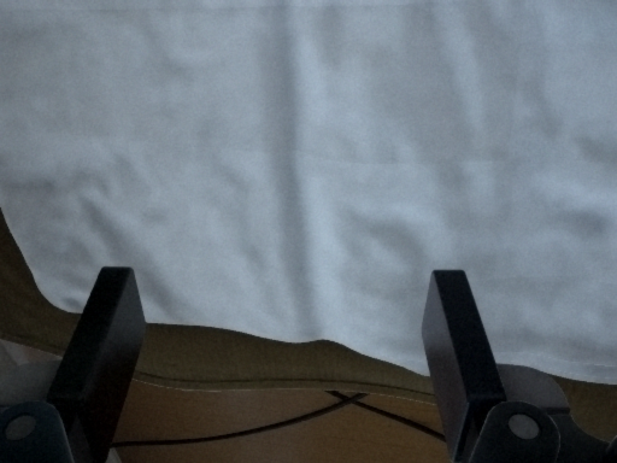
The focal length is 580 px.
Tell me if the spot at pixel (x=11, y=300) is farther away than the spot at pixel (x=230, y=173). Yes.
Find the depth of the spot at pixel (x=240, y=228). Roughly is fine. 22 cm.
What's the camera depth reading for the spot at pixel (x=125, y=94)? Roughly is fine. 21 cm.
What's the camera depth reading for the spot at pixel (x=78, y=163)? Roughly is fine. 25 cm.
